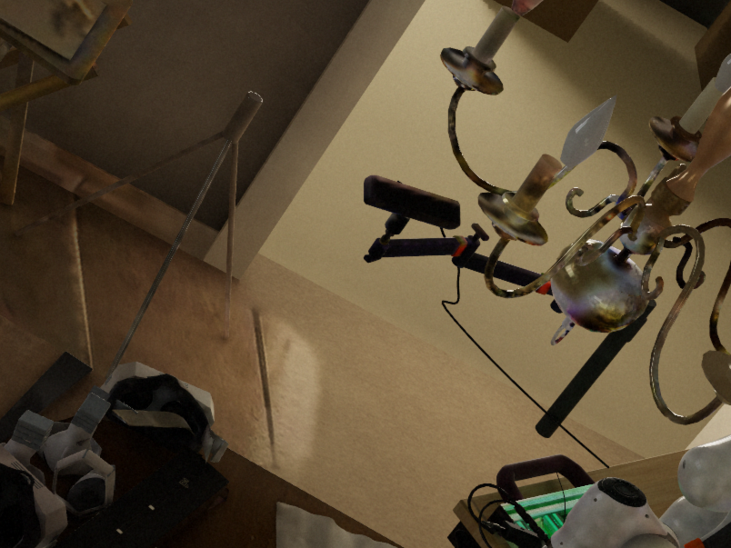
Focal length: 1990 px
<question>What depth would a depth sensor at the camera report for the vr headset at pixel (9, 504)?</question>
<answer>around 2.75 m</answer>
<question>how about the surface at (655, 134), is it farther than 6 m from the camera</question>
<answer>nope</answer>
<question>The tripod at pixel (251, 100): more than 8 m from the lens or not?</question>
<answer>nope</answer>
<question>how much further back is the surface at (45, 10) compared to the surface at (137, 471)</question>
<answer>around 1.16 m</answer>
